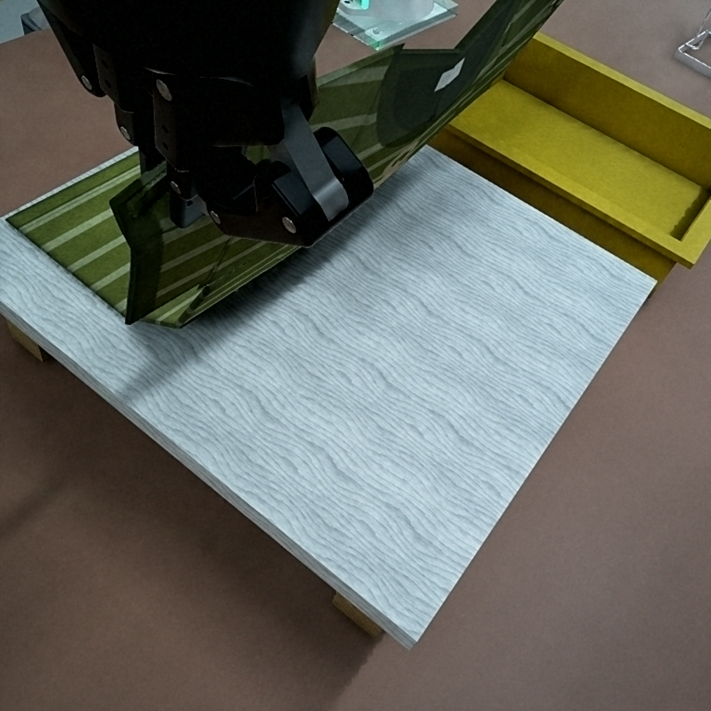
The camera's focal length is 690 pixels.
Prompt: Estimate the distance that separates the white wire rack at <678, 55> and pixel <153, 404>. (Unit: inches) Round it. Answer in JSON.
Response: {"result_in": 41}

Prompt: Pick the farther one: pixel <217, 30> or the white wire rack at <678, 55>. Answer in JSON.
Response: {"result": "white wire rack at <678, 55>"}

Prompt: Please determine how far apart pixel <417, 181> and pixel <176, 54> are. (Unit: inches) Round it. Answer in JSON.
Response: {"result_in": 21}

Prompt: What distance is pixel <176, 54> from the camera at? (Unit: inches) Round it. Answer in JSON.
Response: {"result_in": 6}

